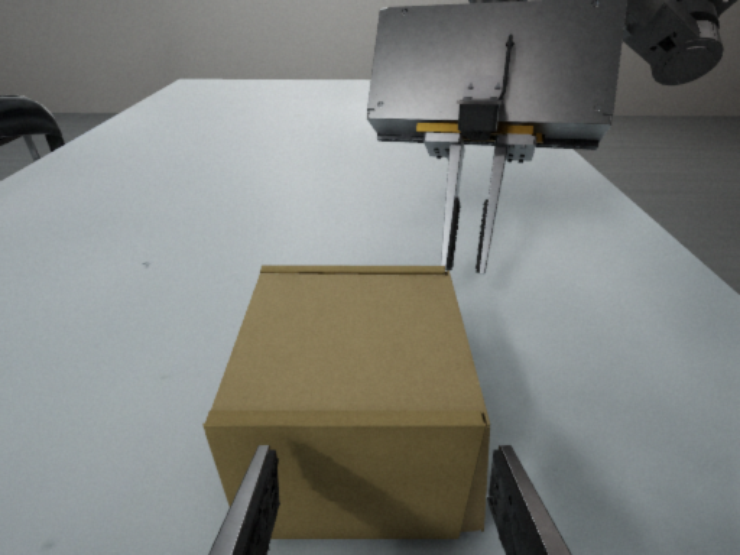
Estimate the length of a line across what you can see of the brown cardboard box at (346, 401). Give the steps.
True size ≈ 12.9 cm
Opposite edges: (346, 264), (346, 539)
Apparent size = 539 - 264 = 275 px
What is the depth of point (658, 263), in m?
0.396
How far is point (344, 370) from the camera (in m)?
0.179
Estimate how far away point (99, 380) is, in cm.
28.1
